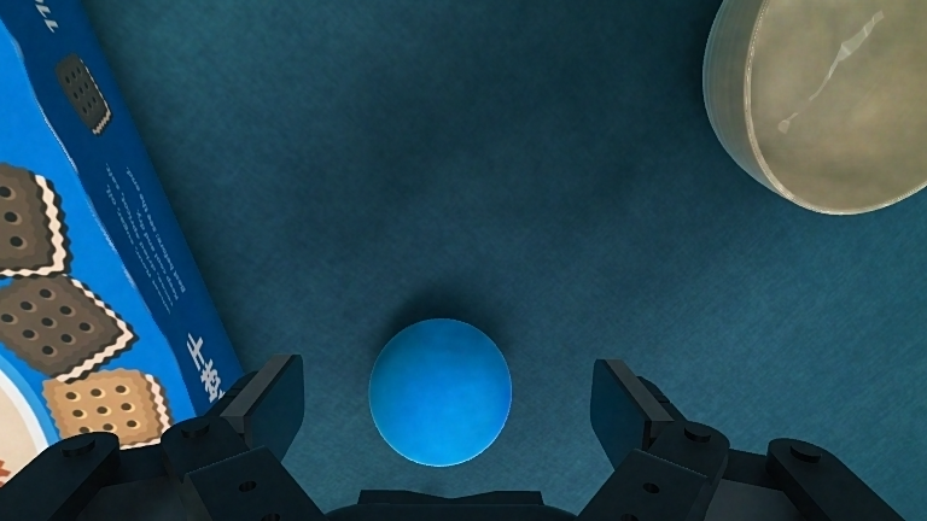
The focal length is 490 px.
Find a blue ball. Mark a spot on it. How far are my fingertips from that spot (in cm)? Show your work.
Where the fingertips would meet: pixel (449, 377), depth ≈ 15.0 cm
Blue ball: pixel (430, 363), depth ≈ 19.2 cm
Forward = object depth − fingertip depth = 19.2 − 15.0 = 4.2 cm
Right of the fingertips ≈ -0.9 cm
Down from the fingertips ≈ 0.5 cm
Straight-line distance = √(forward² + right² + down²) = √(4.2² + (-0.9)² + 0.5²) = 4.3 cm
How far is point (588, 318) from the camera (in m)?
0.258
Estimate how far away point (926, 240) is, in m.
0.283
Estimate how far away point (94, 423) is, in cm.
17.1
